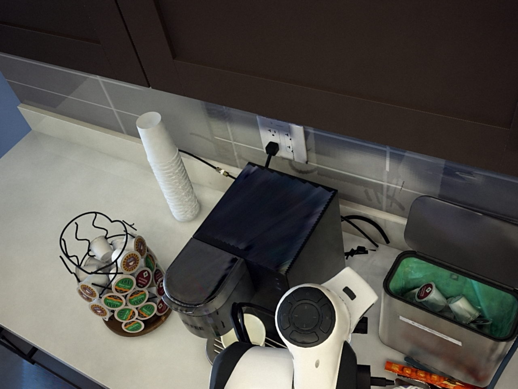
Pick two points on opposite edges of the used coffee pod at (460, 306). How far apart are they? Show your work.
Physical size ≈ 5.5 cm
Edge pixels: (452, 298), (473, 319)
Size in pixels = √((473 − 452)² + (319 − 298)²) = 30 px
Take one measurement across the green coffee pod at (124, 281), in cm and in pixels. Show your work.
Physical size ≈ 5.1 cm
Edge pixels: (116, 294), (129, 274)
Size in pixels = √((129 − 116)² + (294 − 274)²) = 24 px
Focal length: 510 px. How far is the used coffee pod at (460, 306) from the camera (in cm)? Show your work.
Depth = focal length × physical size ÷ size in pixels = 510 × 5.5 ÷ 30 = 93.5 cm
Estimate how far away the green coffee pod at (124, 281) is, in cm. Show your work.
Depth = focal length × physical size ÷ size in pixels = 510 × 5.1 ÷ 24 = 108.4 cm
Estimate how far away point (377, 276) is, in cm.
122.0
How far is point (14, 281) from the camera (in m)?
1.388
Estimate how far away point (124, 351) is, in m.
1.197
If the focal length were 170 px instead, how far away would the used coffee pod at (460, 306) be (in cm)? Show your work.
Depth = focal length × physical size ÷ size in pixels = 170 × 5.5 ÷ 30 = 31.2 cm
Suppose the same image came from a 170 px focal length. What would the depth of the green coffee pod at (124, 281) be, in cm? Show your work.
Depth = focal length × physical size ÷ size in pixels = 170 × 5.1 ÷ 24 = 36.1 cm
